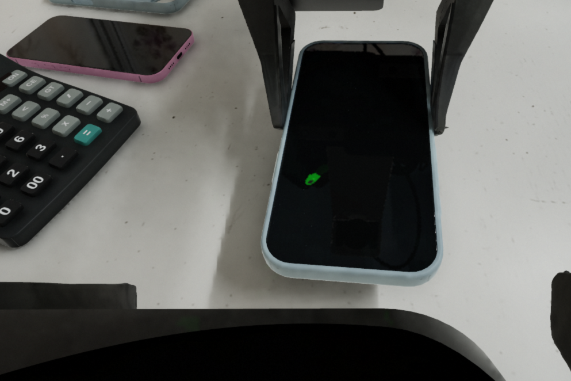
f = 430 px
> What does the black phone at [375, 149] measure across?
Somewhere near 7.0 centimetres.
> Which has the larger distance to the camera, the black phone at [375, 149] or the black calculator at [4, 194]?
The black calculator is the more distant one.
